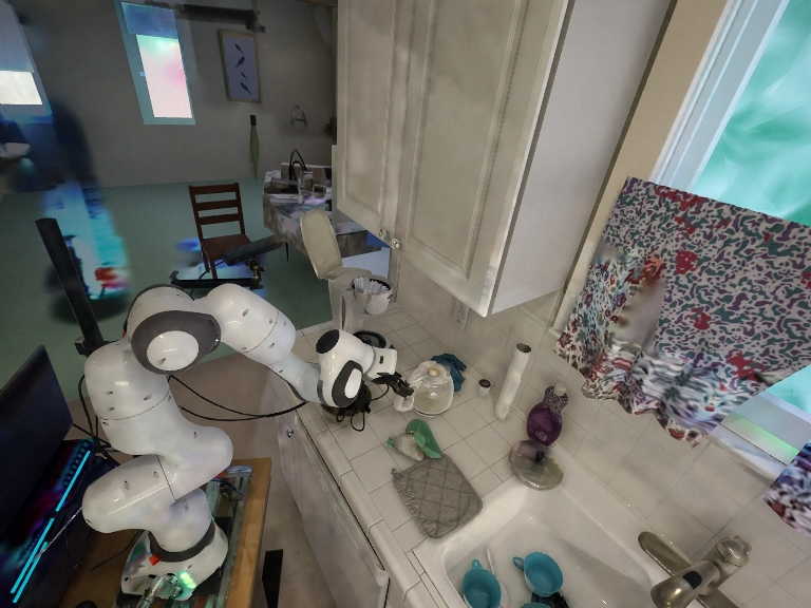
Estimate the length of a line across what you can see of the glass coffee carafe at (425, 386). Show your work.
Physical span ≈ 17.2 cm
Endpoints: (420, 414), (430, 361)
Span in the image = √((430 - 420)² + (414 - 361)²) = 54 px
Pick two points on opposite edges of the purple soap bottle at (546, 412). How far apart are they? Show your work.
Physical span ≈ 9.1 cm
Endpoints: (531, 409), (562, 416)
Span in the image = √((562 - 531)² + (416 - 409)²) = 32 px
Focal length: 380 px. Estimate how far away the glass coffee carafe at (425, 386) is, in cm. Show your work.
Distance = focal length · physical span / span in the image = 380 · 17.2 / 54 = 121.0 cm
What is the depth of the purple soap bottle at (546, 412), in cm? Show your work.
Distance = focal length · physical span / span in the image = 380 · 9.1 / 32 = 108.1 cm
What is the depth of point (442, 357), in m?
1.442
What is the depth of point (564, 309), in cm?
102.8
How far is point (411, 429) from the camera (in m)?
1.158
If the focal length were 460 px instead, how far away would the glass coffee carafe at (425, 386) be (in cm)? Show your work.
Distance = focal length · physical span / span in the image = 460 · 17.2 / 54 = 146.5 cm
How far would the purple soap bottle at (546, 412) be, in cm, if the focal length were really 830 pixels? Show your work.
Distance = focal length · physical span / span in the image = 830 · 9.1 / 32 = 236.0 cm
